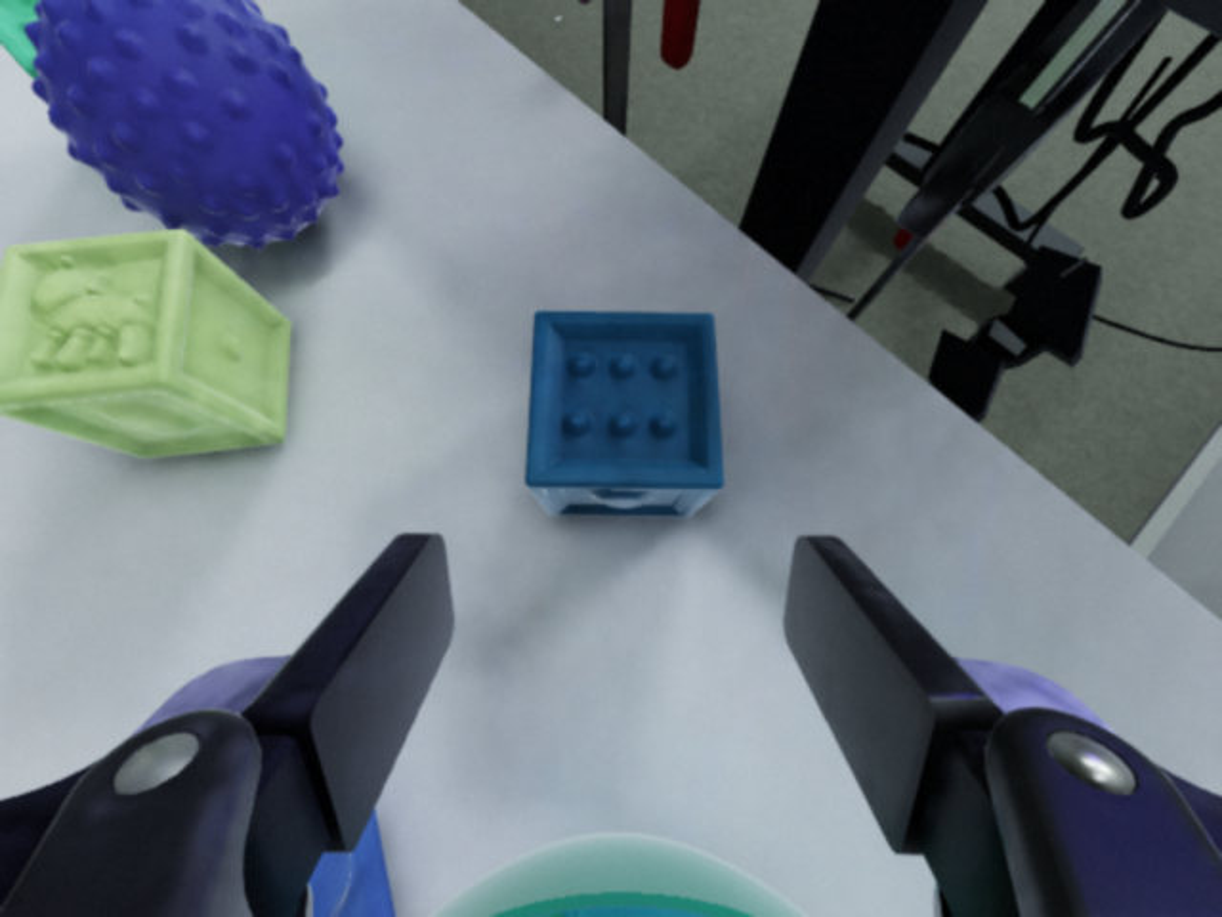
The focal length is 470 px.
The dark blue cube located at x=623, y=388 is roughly 5.3 centimeters across.
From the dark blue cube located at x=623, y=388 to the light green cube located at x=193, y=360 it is 13.7 centimeters.
